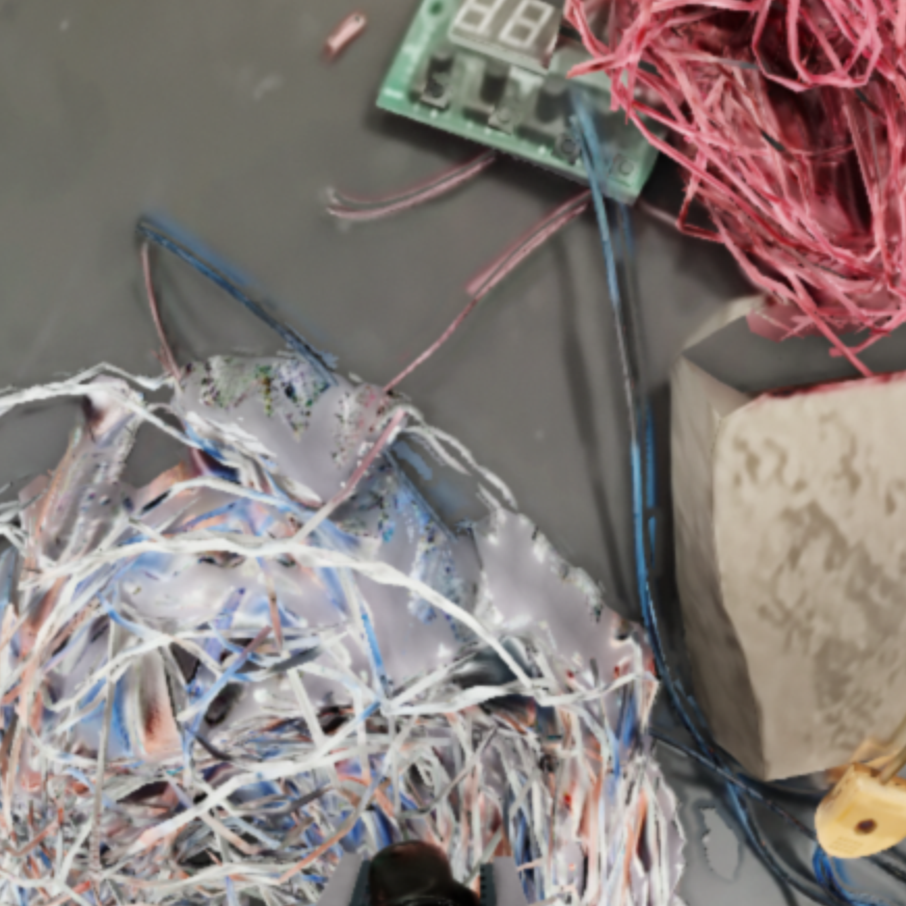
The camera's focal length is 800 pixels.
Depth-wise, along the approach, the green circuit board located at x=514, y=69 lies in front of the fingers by 1.6 inches.
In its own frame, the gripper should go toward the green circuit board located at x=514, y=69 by 0.9 inches right and 8.6 inches up.
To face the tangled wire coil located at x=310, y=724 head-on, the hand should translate 1.2 inches left and 1.6 inches up.
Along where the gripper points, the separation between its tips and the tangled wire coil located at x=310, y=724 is 0.7 inches.
